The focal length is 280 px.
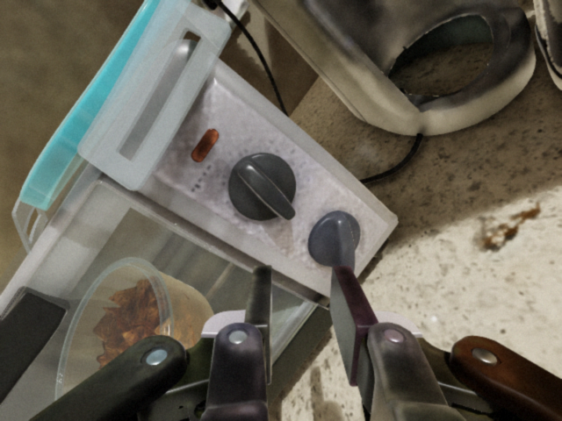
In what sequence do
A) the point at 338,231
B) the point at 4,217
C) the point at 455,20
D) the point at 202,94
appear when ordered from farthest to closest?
the point at 4,217 > the point at 455,20 > the point at 338,231 > the point at 202,94

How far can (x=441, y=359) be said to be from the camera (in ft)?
0.23

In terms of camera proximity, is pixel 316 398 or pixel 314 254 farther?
pixel 316 398

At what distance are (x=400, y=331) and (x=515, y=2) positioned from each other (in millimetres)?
292

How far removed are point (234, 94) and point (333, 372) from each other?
0.722 ft

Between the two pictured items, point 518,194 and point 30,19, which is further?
point 30,19

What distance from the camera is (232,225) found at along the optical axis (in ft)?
0.53

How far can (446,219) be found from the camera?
224 mm

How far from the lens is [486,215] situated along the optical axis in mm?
206

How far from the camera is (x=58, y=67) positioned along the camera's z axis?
33.4 cm

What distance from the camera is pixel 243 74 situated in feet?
1.40

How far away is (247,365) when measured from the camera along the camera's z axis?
61 mm

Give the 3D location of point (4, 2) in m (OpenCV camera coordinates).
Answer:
(-0.289, -0.218, 0.296)

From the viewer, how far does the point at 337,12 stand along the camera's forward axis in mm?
253

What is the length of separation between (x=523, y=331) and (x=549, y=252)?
51 millimetres

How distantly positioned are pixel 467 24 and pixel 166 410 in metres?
0.37

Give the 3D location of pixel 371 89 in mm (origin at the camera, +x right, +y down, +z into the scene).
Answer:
(80, -107, 250)
